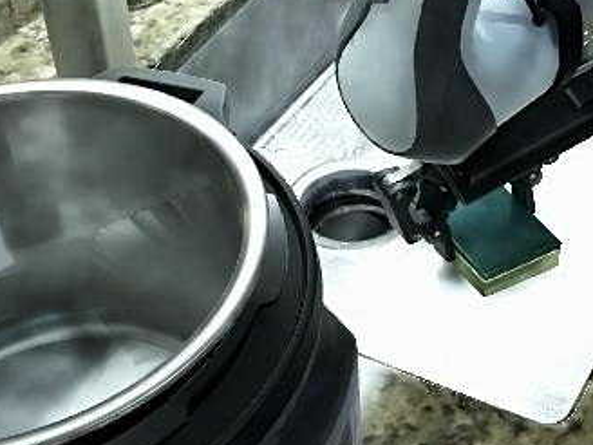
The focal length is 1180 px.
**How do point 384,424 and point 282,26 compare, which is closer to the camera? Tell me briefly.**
Comparing point 384,424 with point 282,26, the nearer to the camera is point 384,424.

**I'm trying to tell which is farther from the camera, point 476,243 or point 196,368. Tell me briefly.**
When point 476,243 and point 196,368 are compared by camera distance, the farther is point 476,243.

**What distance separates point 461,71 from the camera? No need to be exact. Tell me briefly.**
Along the camera's viewing axis, point 461,71 is 23 in out.

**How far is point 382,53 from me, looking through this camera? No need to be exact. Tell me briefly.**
Seen from the camera, point 382,53 lies at a depth of 23 in.

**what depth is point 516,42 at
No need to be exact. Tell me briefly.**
The estimated depth of point 516,42 from the camera is 24 in.

